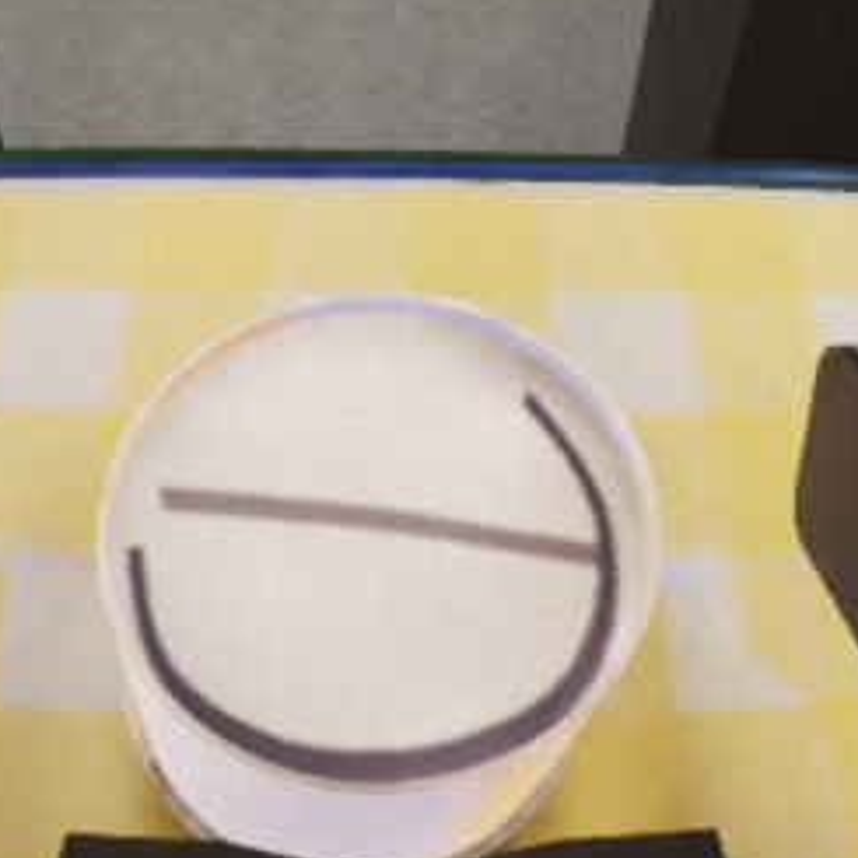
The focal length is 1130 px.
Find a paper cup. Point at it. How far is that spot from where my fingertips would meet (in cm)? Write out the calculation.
Where the fingertips would meet: at (379, 408), depth ~ 11.3 cm
Paper cup: at (450, 597), depth ~ 10.4 cm
Ahead = object depth - fingertip depth = 10.4 - 11.3 = -0.9 cm
Right of the fingertips ~ 0.7 cm
Down from the fingertips ~ 1.7 cm
Total distance = sqrt(ahead**2 + right**2 + down**2) = sqrt((-0.9)**2 + 0.7**2 + 1.7**2) = 2.0 cm
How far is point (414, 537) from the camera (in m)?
0.108
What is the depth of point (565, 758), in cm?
15.8
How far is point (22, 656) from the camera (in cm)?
17.1
